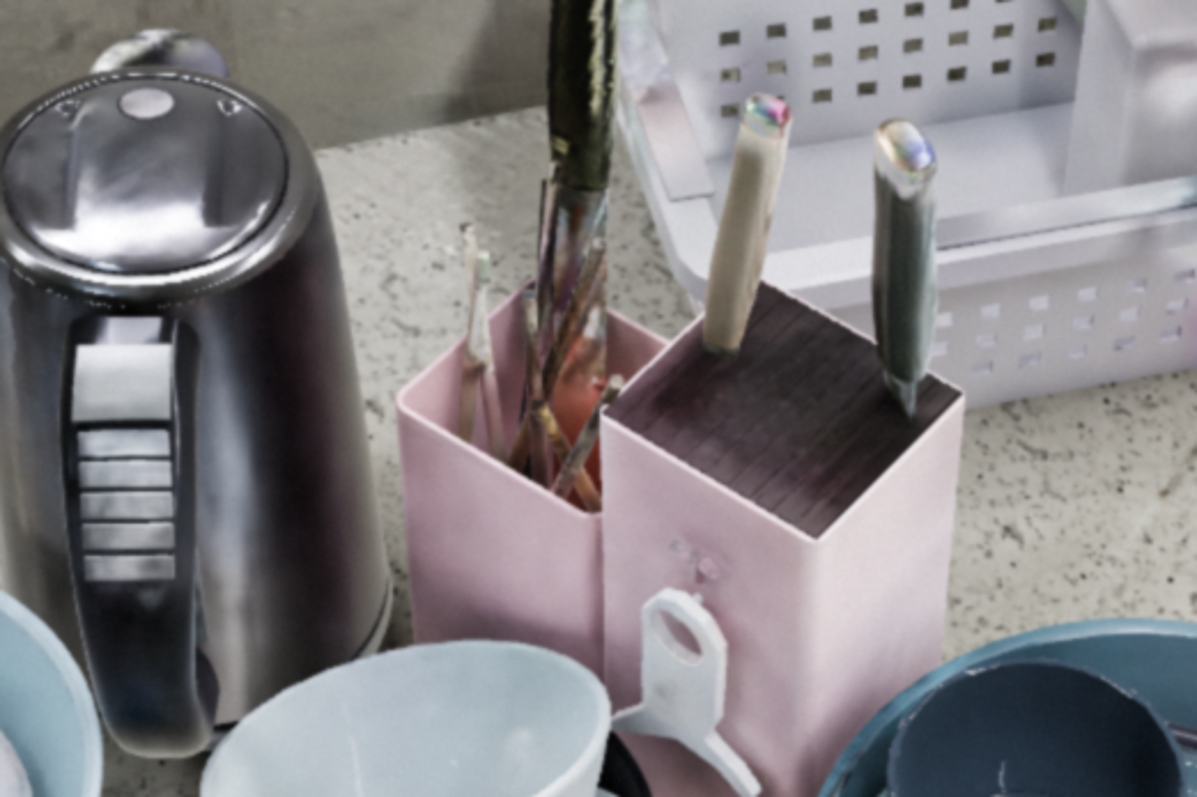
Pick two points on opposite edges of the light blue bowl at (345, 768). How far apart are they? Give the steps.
Real size ≈ 14.4 cm
Edge pixels: (200, 791), (595, 791)
Size in the image = 595 - 200 = 395 px
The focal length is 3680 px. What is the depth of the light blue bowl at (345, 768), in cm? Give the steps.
Depth = focal length · real size / size in the image = 3680 · 14.4 / 395 = 134.2 cm
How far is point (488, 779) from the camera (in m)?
1.395
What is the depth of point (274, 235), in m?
1.313
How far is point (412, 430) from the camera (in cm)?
136.2
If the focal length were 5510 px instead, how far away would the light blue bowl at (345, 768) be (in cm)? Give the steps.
Depth = focal length · real size / size in the image = 5510 · 14.4 / 395 = 200.9 cm
